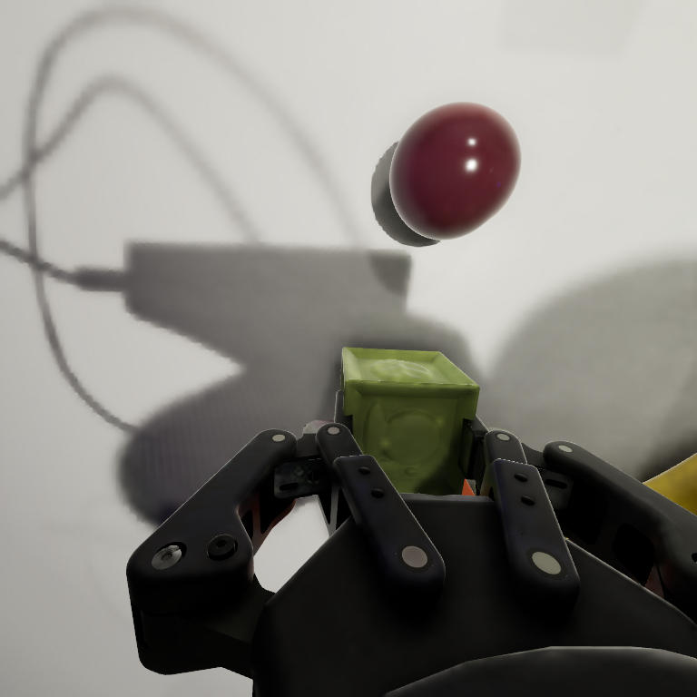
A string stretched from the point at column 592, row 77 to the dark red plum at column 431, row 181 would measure 110 mm.
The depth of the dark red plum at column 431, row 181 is 131 mm.
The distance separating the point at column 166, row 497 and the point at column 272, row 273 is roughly 165 mm.
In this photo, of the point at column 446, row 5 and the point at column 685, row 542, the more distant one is the point at column 446, row 5.
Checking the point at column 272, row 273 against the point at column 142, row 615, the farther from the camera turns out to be the point at column 272, row 273.
